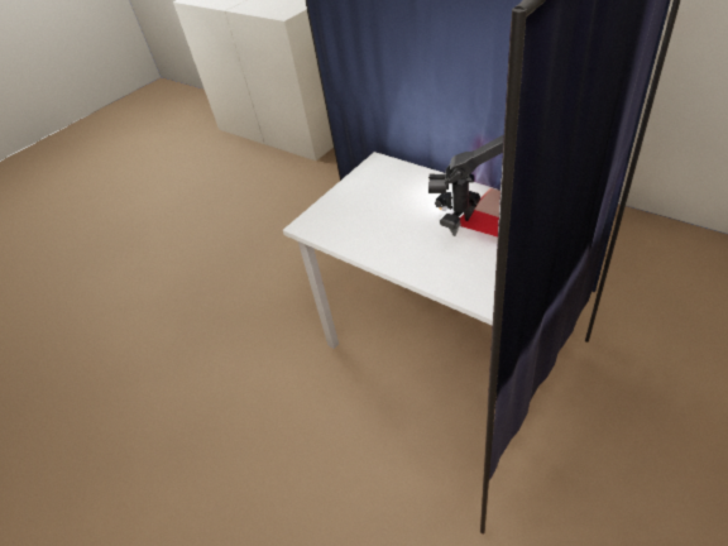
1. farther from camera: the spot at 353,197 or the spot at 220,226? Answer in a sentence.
The spot at 220,226 lies farther out.
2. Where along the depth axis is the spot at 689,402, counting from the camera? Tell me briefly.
Approximately 2.09 m.
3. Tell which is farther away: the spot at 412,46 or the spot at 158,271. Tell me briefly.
The spot at 158,271, I'd say.
